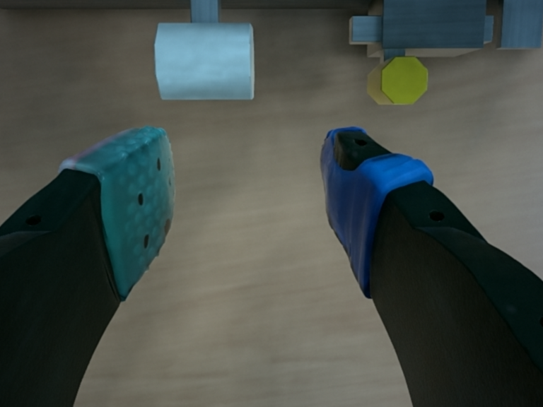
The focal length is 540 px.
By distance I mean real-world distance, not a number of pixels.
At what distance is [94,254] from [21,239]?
0.02 meters

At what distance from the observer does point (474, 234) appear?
3.06 inches

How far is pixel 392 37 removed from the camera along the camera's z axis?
0.481 feet

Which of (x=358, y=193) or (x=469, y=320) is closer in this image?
(x=469, y=320)

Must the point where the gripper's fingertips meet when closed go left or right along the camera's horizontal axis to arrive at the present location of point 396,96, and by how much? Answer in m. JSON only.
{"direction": "right", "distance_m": 0.037}

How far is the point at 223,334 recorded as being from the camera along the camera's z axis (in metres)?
0.20

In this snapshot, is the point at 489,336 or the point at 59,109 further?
the point at 59,109

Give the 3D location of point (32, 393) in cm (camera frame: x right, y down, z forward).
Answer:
(-3.5, 2.7, 7.9)

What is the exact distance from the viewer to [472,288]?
0.06m

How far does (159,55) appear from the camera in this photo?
4.41 inches

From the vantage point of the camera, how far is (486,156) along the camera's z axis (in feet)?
0.61

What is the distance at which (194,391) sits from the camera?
0.20m

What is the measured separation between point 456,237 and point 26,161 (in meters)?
0.16

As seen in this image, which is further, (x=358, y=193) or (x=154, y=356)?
(x=154, y=356)

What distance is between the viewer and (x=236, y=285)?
0.19 m

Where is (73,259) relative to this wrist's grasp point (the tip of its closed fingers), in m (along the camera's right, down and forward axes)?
(-0.026, 0.021, -0.031)

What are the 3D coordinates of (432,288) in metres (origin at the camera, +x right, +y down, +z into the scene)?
(0.023, 0.012, 0.076)

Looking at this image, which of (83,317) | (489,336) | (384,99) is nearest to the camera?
(489,336)

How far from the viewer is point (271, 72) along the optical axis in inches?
7.13

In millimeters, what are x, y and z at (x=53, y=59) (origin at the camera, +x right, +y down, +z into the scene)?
(-72, -48, 181)

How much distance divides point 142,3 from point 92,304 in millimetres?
108

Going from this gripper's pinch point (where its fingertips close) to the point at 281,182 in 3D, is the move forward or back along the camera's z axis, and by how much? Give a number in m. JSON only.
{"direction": "forward", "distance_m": 0.071}

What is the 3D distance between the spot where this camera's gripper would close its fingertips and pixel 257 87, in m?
0.07

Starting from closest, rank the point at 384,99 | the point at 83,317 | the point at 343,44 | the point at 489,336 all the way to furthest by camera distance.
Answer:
the point at 489,336
the point at 83,317
the point at 384,99
the point at 343,44

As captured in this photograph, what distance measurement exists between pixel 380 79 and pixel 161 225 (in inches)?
2.72

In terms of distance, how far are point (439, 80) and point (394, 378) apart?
0.11m

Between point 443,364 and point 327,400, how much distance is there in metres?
0.14
